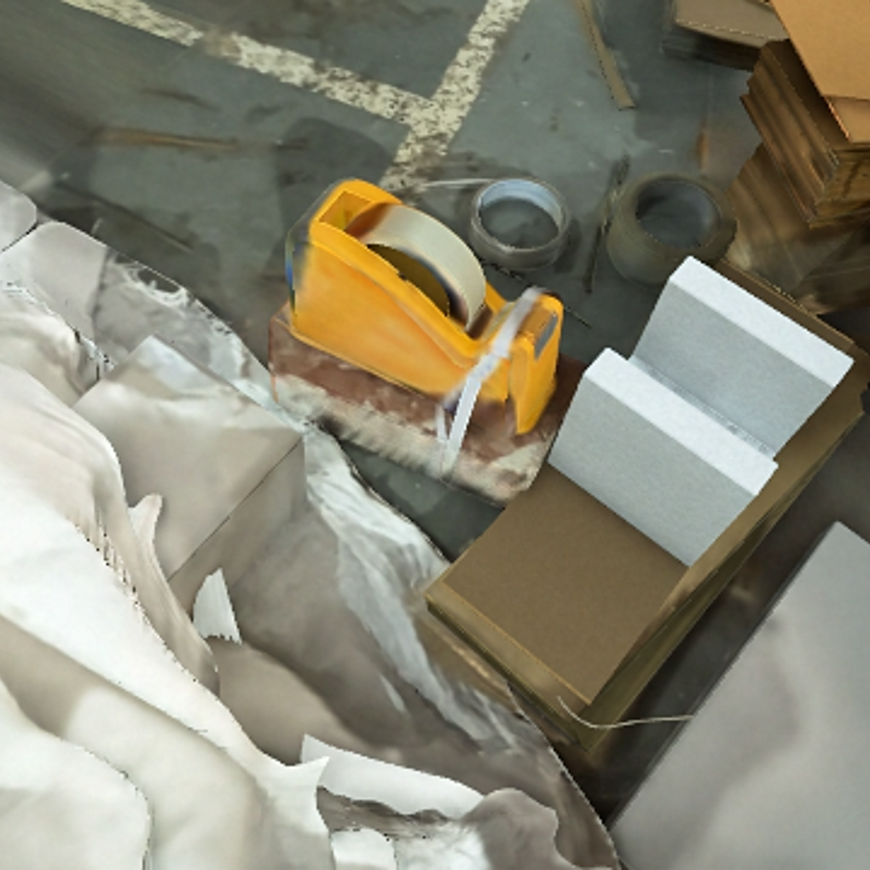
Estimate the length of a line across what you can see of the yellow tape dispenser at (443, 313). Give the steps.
True span ≈ 20.4 cm
Edge pixels: (287, 232), (553, 371)
Span in pixels = √((553 − 287)² + (371 − 232)²) = 300 px
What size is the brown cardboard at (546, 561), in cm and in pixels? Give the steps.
True span ≈ 12.6 cm
Edge pixels: (495, 521), (640, 637)
Span in pixels = √((640 − 495)² + (637 − 521)²) = 186 px
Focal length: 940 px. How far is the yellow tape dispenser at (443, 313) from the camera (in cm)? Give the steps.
Depth = focal length × true span ÷ span in pixels = 940 × 20.4 ÷ 300 = 63.9 cm
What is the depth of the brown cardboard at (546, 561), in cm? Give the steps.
Depth = focal length × true span ÷ span in pixels = 940 × 12.6 ÷ 186 = 63.7 cm
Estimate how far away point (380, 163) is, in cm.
87.7
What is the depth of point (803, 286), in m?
0.77
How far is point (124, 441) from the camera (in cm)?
59.1
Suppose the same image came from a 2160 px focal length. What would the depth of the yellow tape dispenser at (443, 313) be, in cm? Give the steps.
Depth = focal length × true span ÷ span in pixels = 2160 × 20.4 ÷ 300 = 146.9 cm
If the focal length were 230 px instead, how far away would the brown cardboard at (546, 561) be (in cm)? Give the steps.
Depth = focal length × true span ÷ span in pixels = 230 × 12.6 ÷ 186 = 15.6 cm
